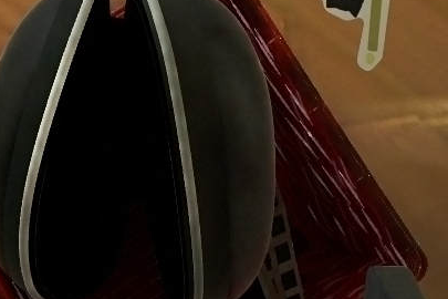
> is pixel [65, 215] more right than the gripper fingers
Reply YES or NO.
NO
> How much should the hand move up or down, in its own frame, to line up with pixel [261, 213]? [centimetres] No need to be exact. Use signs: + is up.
-3
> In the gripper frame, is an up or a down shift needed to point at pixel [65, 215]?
down
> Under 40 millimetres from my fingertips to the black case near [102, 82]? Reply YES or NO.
NO
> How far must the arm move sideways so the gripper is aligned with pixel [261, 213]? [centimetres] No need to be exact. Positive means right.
4
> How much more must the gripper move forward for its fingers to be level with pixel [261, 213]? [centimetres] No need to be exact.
6
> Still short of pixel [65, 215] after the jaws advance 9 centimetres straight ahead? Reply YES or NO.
YES
